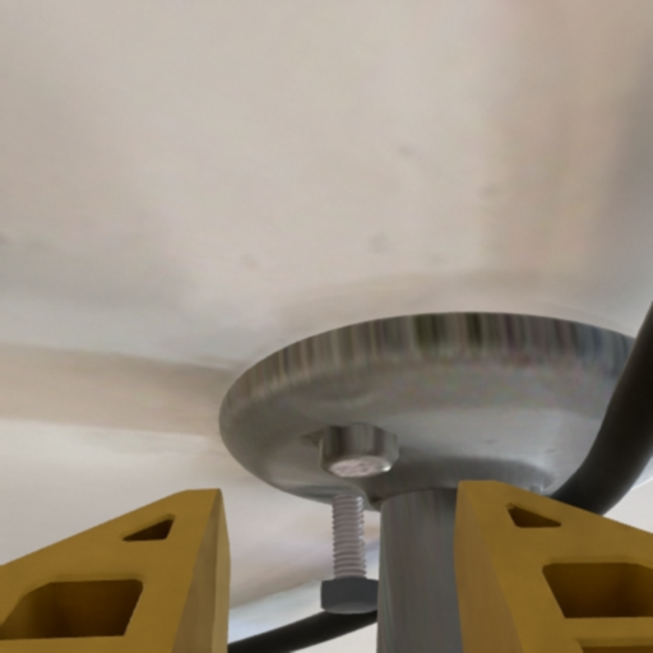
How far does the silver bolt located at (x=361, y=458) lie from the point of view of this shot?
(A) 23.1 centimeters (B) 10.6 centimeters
(B) 10.6 centimeters
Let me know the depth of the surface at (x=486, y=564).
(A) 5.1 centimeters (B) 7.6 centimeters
(B) 7.6 centimeters
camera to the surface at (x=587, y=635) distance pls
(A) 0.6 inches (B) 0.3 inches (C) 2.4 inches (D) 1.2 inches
(C) 2.4 inches
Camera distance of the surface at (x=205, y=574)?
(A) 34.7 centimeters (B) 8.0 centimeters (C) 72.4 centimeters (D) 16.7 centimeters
(B) 8.0 centimeters
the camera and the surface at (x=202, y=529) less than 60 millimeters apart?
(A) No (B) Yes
(A) No
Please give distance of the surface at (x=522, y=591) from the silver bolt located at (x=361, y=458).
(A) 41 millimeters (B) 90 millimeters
(A) 41 millimeters
